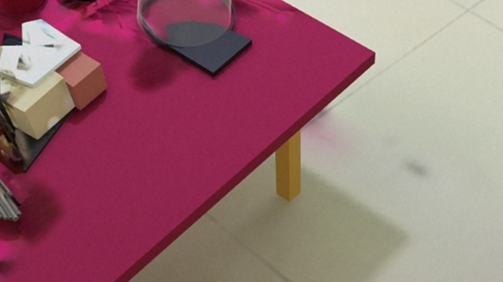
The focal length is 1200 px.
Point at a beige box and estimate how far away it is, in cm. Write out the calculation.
Pixel: (47, 94)
Edge pixels: (4, 107), (78, 44)
Size in the image = sqrt((78 - 4)^2 + (107 - 44)^2) = 97 px
Real size ≈ 17.1 cm
Depth = focal length * real size / size in the image = 1200 * 17.1 / 97 = 211.5 cm
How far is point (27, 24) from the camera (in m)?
2.101
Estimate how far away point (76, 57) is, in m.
2.069
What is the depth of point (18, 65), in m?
2.038
